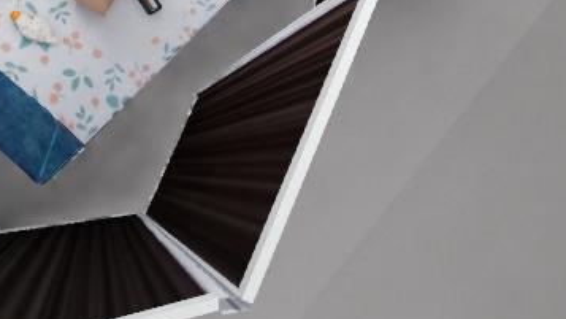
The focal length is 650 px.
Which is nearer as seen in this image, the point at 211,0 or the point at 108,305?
the point at 108,305

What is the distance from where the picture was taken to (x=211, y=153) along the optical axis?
1645 mm

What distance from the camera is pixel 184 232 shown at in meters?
1.520

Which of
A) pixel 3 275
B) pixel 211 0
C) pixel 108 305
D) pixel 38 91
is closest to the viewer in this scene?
pixel 108 305

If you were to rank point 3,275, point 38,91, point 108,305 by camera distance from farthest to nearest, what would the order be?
point 38,91
point 3,275
point 108,305

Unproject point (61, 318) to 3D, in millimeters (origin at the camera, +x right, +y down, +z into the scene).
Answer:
(-315, 224, 962)

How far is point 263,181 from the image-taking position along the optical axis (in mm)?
1055

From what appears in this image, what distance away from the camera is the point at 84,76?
1.804m

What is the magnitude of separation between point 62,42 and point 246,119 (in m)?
0.677

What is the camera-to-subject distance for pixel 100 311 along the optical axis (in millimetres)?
946

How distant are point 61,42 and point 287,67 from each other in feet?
2.695

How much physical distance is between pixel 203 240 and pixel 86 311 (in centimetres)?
35.6

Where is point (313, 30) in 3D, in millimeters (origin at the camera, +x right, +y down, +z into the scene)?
(56, -240, 1192)

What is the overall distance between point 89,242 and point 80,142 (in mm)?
271

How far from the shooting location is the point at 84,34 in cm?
180.5

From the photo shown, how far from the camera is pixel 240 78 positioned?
1.747m

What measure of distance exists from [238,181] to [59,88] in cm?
80.1

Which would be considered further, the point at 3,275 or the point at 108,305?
the point at 3,275

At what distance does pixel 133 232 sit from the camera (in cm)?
183.1

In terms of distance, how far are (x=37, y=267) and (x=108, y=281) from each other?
15.36 inches

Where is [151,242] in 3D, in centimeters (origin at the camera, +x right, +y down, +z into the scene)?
(-31.2, 19.4, 158.1)

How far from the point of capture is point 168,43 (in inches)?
73.62

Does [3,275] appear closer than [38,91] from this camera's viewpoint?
Yes
